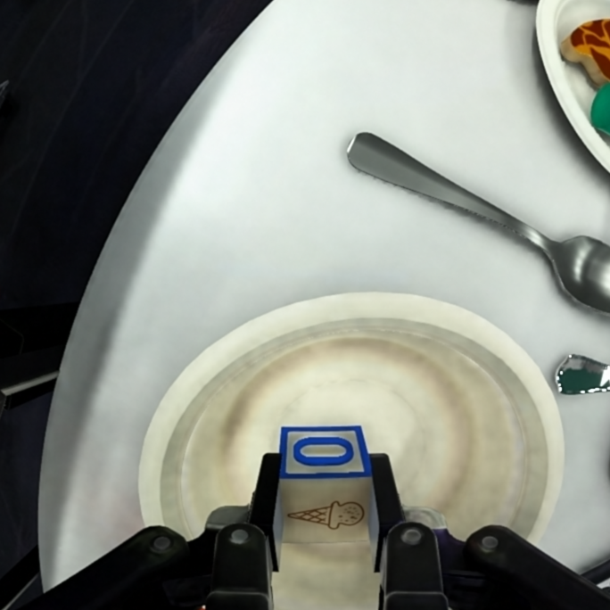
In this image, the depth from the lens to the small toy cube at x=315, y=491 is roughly 118 mm.
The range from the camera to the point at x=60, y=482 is 189 mm.
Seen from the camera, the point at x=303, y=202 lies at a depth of 179 mm.
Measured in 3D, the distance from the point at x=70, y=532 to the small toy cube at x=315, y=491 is 178 mm.
